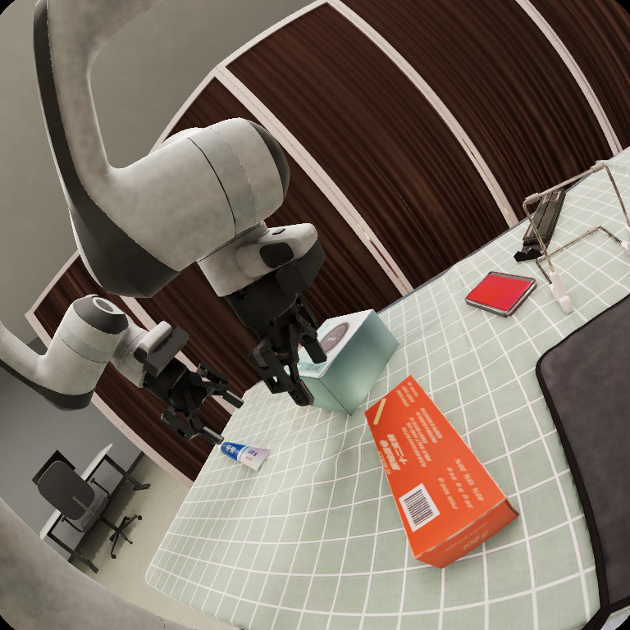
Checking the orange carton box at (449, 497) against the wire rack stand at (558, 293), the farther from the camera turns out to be the wire rack stand.
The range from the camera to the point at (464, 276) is 576mm.
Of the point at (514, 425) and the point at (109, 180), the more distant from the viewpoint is the point at (514, 425).
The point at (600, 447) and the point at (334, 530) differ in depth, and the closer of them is the point at (600, 447).
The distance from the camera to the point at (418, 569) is 195mm.
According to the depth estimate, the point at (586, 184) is 442mm from the camera.
